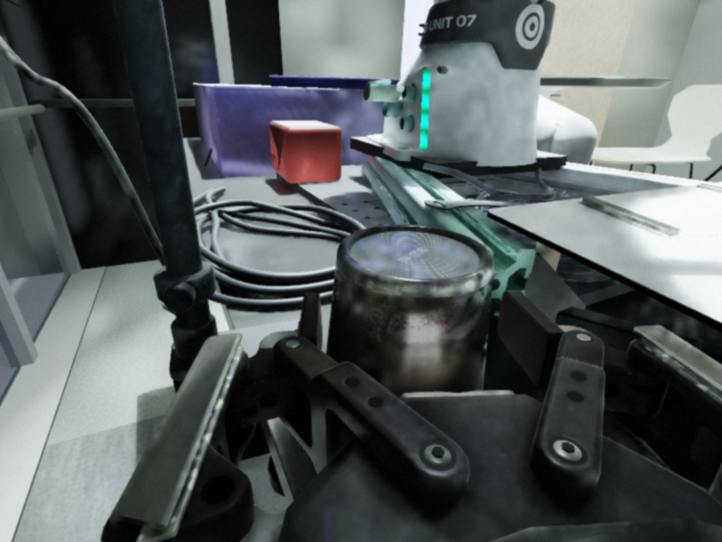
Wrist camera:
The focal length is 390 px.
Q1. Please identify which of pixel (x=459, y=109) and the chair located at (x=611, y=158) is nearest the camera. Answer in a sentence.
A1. Between pixel (x=459, y=109) and the chair located at (x=611, y=158), the one more in the foreground is pixel (x=459, y=109).

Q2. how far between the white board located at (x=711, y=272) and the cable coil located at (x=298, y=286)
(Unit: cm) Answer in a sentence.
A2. The cable coil located at (x=298, y=286) lies at a distance from the white board located at (x=711, y=272) of about 20.2 centimeters.

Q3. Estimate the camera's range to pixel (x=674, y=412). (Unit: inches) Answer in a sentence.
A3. Pixel (x=674, y=412) lies at roughly 4.5 inches from the camera.

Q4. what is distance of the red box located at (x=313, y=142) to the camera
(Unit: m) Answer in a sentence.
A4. The red box located at (x=313, y=142) is at a depth of 0.481 meters.

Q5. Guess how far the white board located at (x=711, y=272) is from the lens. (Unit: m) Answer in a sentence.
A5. The white board located at (x=711, y=272) sits 0.167 meters from the camera.

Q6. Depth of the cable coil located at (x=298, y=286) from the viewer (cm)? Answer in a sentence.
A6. In this image, the depth of the cable coil located at (x=298, y=286) is roughly 24.1 centimeters.

